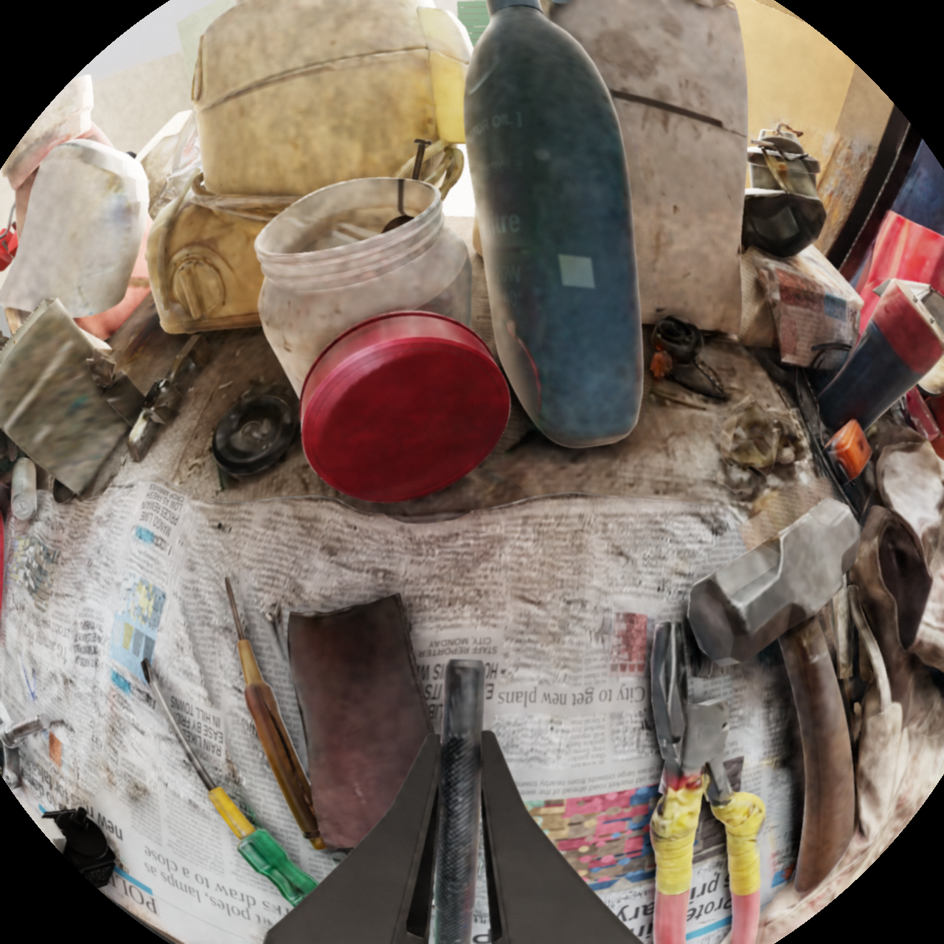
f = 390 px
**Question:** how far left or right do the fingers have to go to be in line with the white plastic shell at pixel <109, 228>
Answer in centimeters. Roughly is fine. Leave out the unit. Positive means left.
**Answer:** +26

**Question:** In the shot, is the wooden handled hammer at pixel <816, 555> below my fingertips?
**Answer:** No

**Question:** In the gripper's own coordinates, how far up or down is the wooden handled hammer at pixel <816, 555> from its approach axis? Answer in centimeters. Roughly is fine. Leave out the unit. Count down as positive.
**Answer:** -3

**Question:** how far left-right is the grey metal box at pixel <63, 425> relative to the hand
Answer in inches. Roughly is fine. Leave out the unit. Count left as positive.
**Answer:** +10

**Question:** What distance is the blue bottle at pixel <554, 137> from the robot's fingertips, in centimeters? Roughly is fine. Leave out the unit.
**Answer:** 19

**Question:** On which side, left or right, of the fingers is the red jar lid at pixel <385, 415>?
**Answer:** left

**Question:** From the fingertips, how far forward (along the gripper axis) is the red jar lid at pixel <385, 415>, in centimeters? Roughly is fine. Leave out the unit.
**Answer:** 6

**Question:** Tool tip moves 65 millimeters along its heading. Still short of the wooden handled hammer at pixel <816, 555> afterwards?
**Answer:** No

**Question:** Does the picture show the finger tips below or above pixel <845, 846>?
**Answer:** Above

